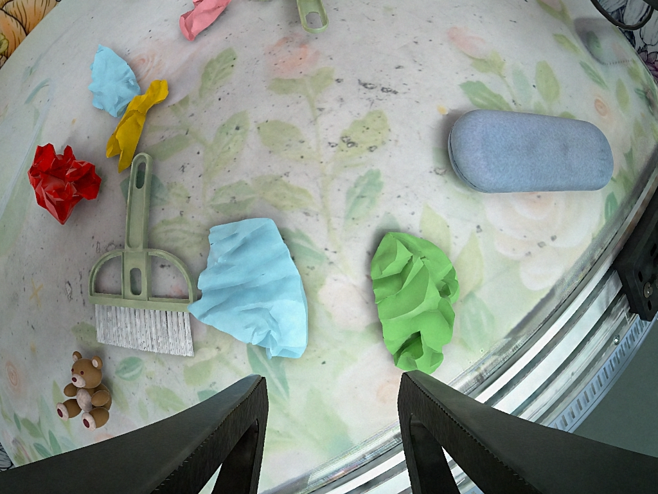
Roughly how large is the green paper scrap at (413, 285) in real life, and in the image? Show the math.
Actual size ≈ 9.0 cm
Edges: (401, 369), (421, 238)
Apparent size = √((421 - 401)² + (369 - 238)²) = 133 px
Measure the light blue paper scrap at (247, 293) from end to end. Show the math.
Actual size ≈ 7.7 cm
Edges: (247, 219), (247, 343)
Apparent size = 343 - 219 = 124 px
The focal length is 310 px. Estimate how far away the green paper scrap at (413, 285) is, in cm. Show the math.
Depth = focal length · actual size / apparent size = 310 · 9.0 / 133 = 21.0 cm
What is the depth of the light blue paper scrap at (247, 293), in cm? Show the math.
Depth = focal length · actual size / apparent size = 310 · 7.7 / 124 = 19.2 cm
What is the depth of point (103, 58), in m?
0.199
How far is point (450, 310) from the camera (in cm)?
18.7
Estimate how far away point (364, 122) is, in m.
0.212
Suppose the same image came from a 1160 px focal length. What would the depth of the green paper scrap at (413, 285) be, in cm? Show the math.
Depth = focal length · actual size / apparent size = 1160 · 9.0 / 133 = 78.5 cm
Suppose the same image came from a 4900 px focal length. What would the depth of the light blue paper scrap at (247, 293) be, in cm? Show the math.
Depth = focal length · actual size / apparent size = 4900 · 7.7 / 124 = 304.3 cm
